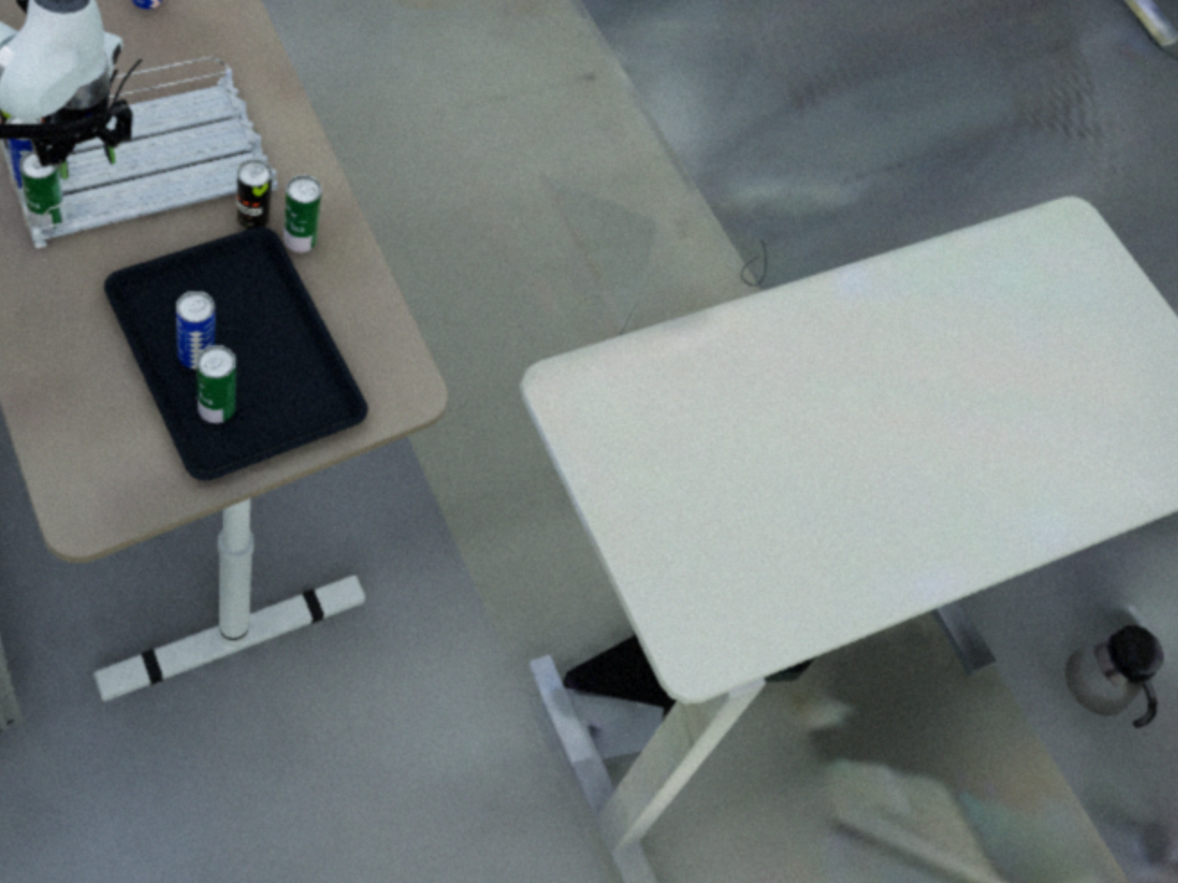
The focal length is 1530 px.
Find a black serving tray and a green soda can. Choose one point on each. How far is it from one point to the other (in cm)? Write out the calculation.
Black serving tray: at (288, 367), depth ≈ 227.8 cm
Green soda can: at (223, 392), depth ≈ 213.3 cm
Difference in the image plane ≈ 6.7 cm
Depth difference = 227.8 − 213.3 = 14.5 cm
Distance = √(difference in the image plane² + depth difference²) = √(6.7² + 14.5²) = 16.0 cm
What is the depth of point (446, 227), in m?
3.603
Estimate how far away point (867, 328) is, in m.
2.529
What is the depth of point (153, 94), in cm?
252.5
